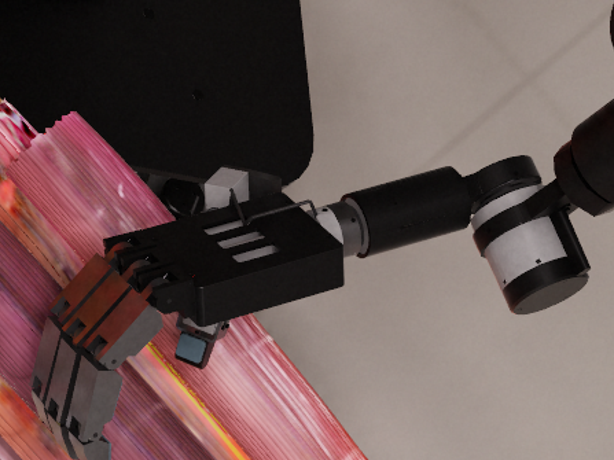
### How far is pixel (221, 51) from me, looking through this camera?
11.3 feet

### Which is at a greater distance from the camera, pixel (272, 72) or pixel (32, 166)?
pixel (272, 72)

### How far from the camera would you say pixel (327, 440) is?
8.5 feet

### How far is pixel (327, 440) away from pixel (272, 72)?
3.1 feet

